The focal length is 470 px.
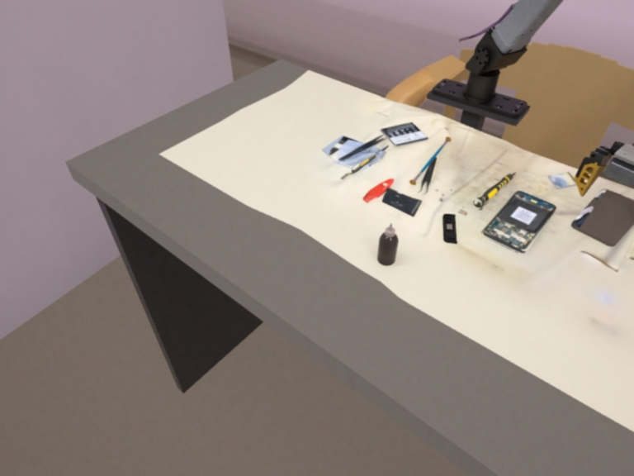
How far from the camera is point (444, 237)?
74.0 centimetres

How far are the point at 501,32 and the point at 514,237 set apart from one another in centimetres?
43.1

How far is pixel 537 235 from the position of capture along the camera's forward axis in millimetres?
744

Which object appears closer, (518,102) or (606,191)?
(606,191)

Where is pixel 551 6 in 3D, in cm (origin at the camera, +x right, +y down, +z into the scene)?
(40.7, -40.2, 81.7)

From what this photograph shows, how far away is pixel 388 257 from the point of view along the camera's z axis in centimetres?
68.8

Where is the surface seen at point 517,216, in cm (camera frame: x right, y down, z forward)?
(32.9, -3.5, 77.4)

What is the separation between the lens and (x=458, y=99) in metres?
1.05

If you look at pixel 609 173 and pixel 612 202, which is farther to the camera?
pixel 612 202

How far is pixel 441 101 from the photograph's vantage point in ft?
3.50

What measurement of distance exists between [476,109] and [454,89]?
79mm

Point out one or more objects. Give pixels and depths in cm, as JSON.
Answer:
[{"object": "straight black tweezers", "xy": [367, 148], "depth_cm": 91.7}, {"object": "phone battery", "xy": [405, 138], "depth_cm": 94.4}, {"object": "dark dropper bottle", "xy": [387, 243], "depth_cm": 67.2}, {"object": "black phone component", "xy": [447, 228], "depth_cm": 75.5}, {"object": "dark brown phone", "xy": [611, 211], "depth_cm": 77.5}, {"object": "disassembled phone", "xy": [520, 220], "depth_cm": 76.8}]

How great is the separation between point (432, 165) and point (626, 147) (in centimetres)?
30.4

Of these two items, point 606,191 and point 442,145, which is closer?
point 606,191

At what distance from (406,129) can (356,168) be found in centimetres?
18.1

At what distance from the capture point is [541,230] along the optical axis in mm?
747

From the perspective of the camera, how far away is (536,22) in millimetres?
852

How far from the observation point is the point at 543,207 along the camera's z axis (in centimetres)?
78.5
